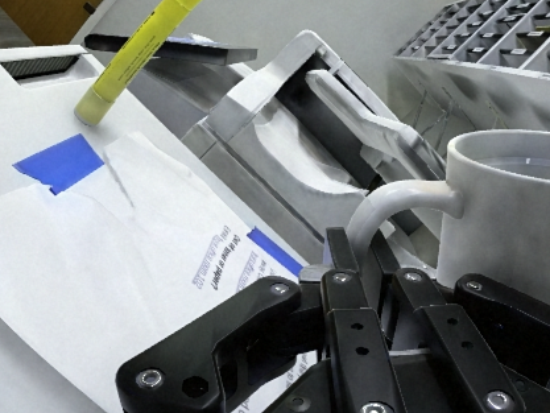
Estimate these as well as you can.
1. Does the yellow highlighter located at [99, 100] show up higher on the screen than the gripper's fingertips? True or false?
True.
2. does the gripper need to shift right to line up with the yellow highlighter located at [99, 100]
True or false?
False.
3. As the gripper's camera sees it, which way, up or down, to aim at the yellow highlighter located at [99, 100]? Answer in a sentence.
Nudge it up.
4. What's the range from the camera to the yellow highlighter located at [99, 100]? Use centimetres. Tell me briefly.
Approximately 24.2cm.
